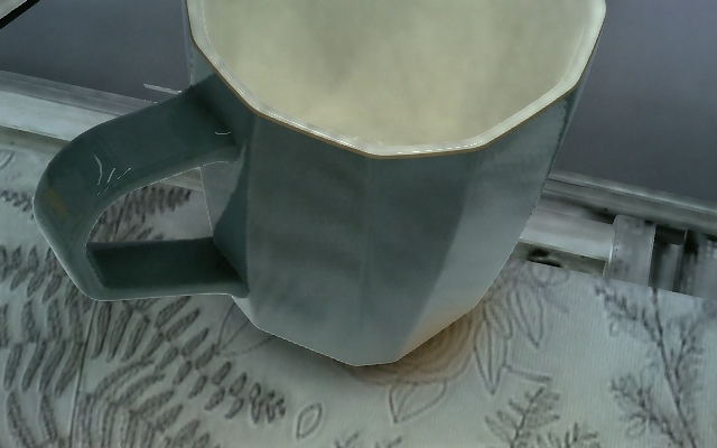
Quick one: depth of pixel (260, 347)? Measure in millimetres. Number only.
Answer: 411
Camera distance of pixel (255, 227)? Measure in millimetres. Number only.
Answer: 347
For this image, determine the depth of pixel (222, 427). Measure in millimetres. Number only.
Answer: 399
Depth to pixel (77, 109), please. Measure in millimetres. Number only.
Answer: 460
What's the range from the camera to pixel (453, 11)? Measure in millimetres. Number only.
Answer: 386
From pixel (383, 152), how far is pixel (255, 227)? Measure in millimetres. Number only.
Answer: 50
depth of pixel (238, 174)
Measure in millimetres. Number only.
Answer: 333
